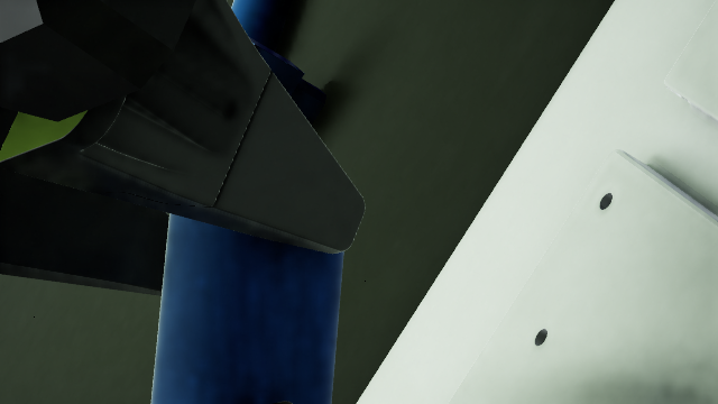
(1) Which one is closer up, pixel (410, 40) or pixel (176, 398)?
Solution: pixel (176, 398)
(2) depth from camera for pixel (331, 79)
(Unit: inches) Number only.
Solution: 29.4
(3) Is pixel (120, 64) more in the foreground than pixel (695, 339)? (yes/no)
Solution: Yes
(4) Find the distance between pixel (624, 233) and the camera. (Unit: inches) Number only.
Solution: 22.6
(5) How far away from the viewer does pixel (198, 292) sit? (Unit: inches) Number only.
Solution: 20.8
